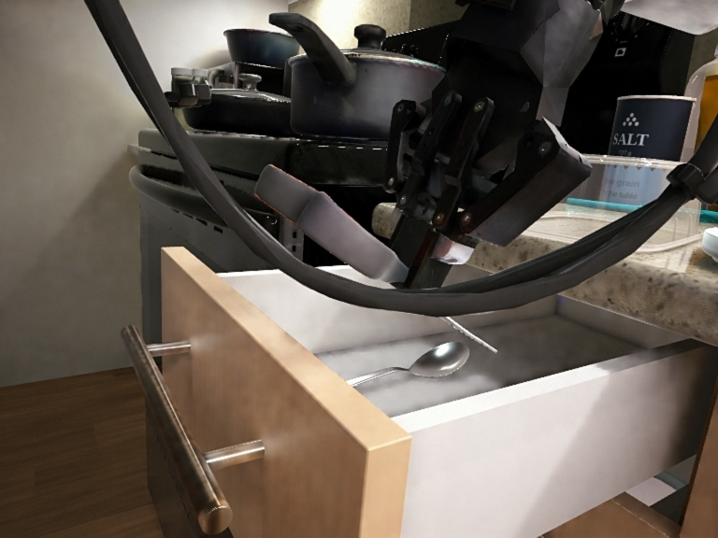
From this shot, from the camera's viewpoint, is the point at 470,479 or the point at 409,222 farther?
the point at 409,222

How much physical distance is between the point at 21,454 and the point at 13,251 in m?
0.677

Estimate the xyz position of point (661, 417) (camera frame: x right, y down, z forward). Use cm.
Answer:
(18.8, 9.2, 31.2)

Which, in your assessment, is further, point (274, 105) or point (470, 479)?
point (274, 105)

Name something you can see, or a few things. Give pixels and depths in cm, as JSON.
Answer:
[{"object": "metal spoon", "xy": [449, 355], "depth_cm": 44.6}]

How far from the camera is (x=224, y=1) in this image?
1861mm

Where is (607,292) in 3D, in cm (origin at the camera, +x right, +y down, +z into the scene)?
(14.9, 1.4, 30.1)

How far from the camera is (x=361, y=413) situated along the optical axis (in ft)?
0.577

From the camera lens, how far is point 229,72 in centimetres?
154.4

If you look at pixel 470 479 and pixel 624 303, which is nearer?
pixel 470 479

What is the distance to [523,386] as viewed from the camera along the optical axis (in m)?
0.242

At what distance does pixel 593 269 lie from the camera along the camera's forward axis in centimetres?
12.9

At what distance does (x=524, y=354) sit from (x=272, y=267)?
0.260 meters

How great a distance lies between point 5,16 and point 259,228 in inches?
75.11

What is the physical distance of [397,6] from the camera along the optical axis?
1415 mm

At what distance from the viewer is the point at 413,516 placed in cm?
20.7

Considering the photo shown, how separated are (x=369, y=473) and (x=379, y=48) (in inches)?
22.43

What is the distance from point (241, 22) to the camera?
1.910 m
